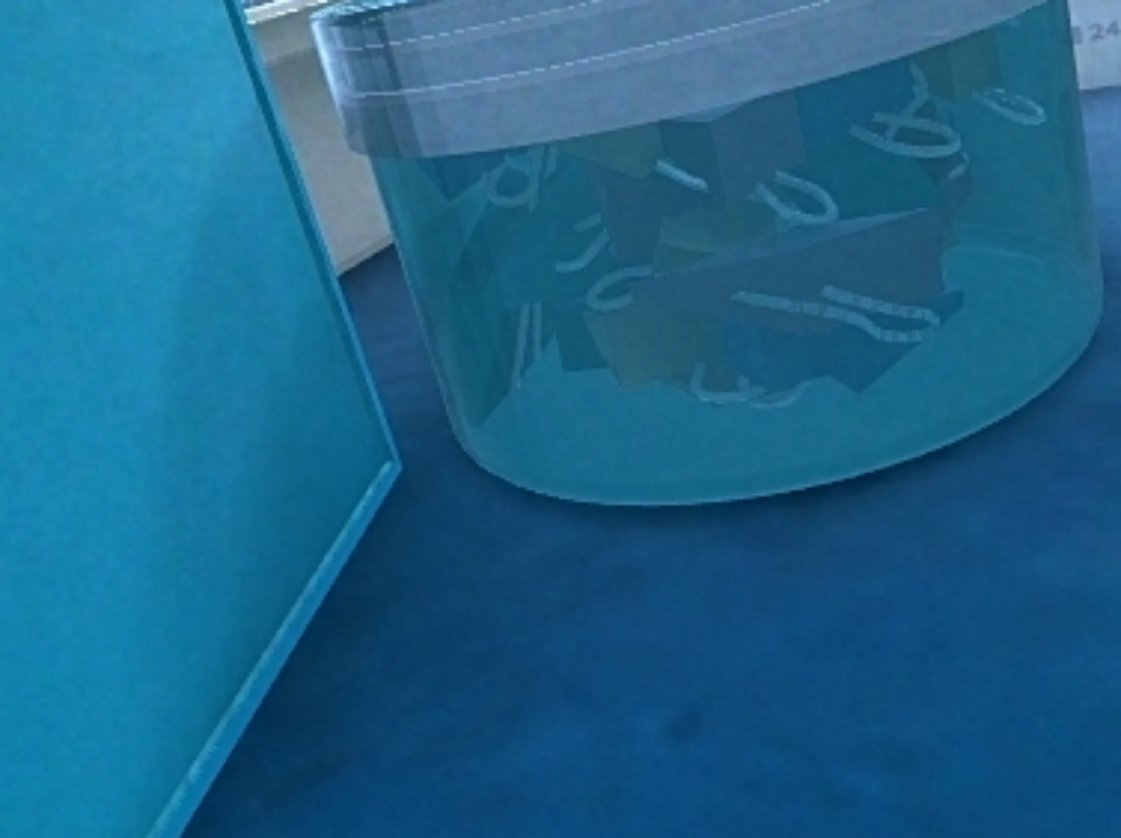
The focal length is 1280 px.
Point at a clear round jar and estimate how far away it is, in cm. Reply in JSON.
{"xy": [967, 206], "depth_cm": 14.2}
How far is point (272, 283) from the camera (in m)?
0.163
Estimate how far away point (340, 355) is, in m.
0.179
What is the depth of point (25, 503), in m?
0.109
